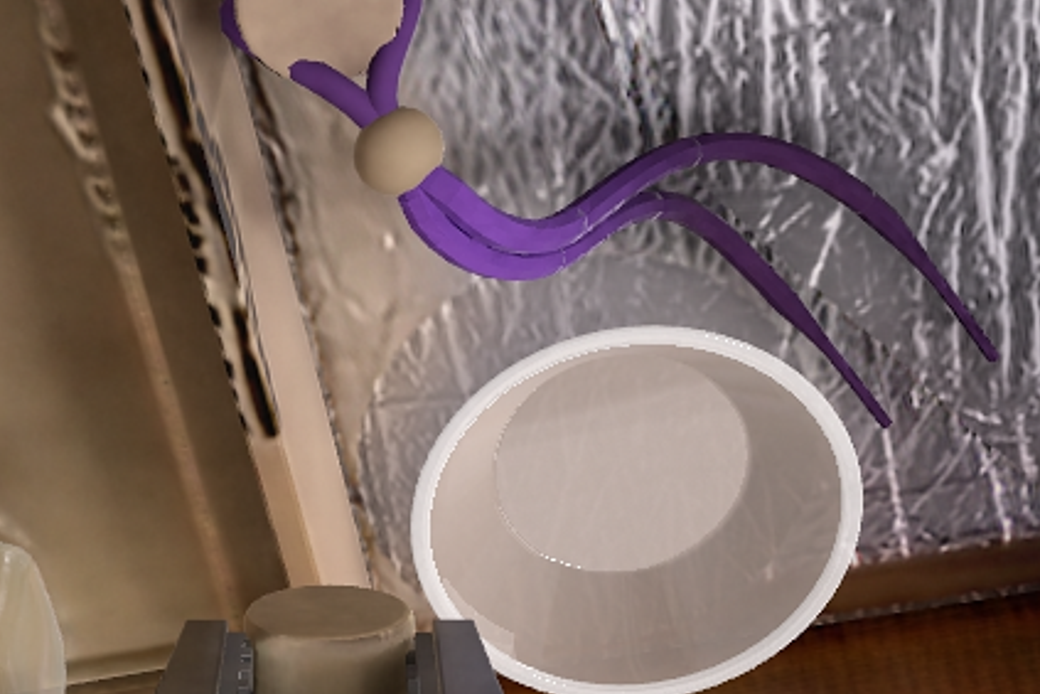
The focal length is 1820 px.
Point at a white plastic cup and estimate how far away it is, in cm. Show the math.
Pixel: (586, 510)
Edges: (418, 576), (855, 451)
Size in pixels = √((855 − 418)² + (576 − 451)²) = 455 px
Actual size ≈ 7.0 cm
Depth = focal length × actual size / size in pixels = 1820 × 7.0 / 455 = 28.0 cm
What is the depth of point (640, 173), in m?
0.24
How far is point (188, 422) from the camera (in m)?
0.29
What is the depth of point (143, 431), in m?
0.30
